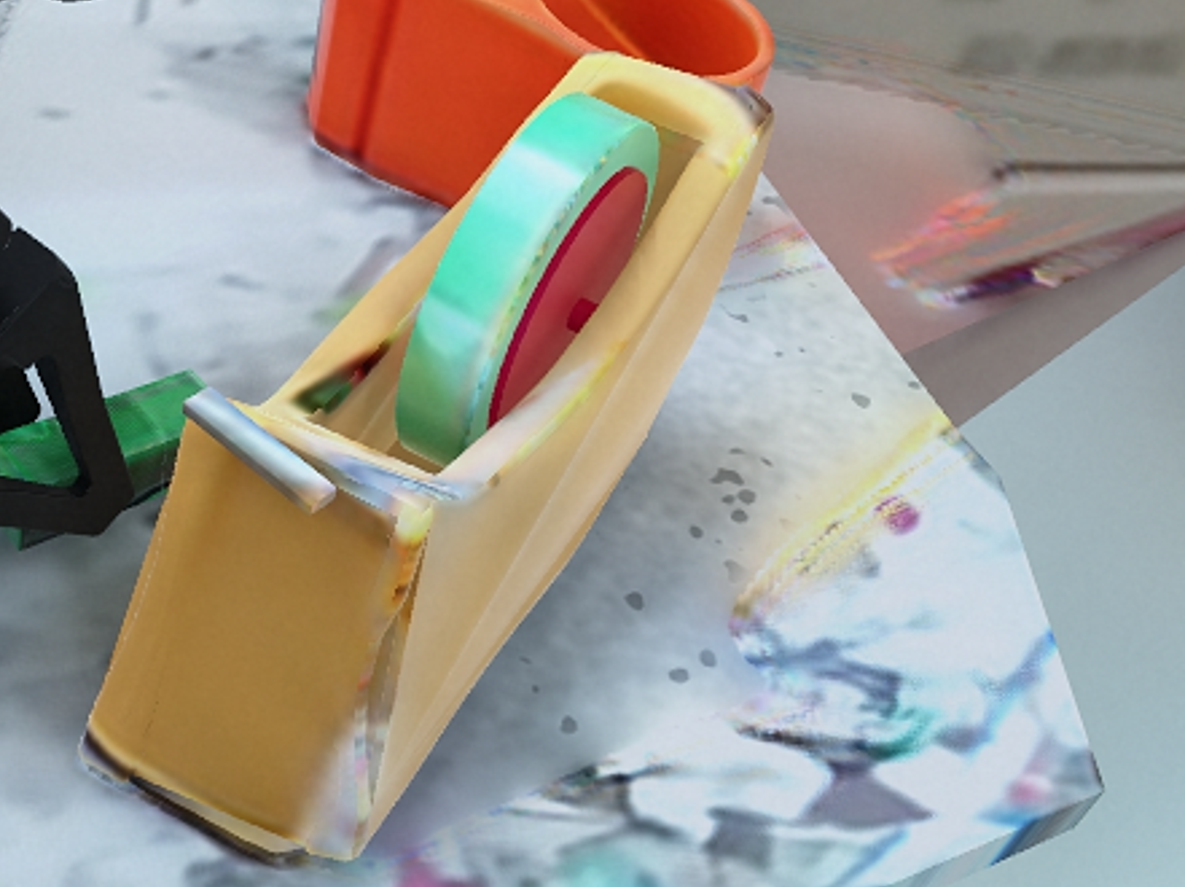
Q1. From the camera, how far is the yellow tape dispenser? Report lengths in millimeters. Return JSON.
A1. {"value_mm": 352}

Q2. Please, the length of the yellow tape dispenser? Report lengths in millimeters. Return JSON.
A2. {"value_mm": 213}

